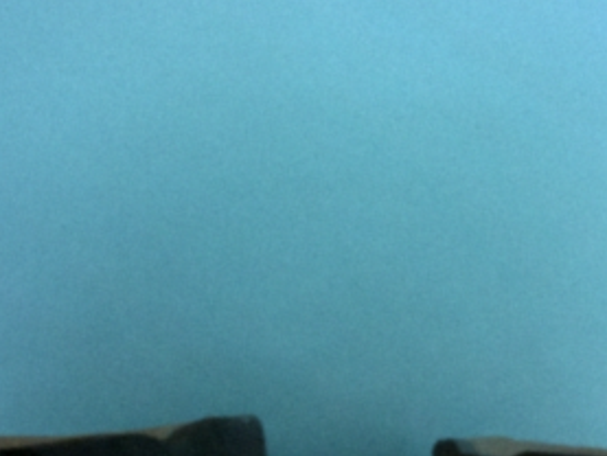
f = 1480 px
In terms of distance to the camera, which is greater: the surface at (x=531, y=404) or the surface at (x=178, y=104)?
surface at (x=178, y=104)
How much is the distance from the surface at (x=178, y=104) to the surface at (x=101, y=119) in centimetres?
0.7
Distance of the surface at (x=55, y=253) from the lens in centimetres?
12.2
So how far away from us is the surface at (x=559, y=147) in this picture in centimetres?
12.4
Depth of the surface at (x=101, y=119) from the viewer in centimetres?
13.0
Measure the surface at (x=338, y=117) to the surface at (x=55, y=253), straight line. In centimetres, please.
2.7
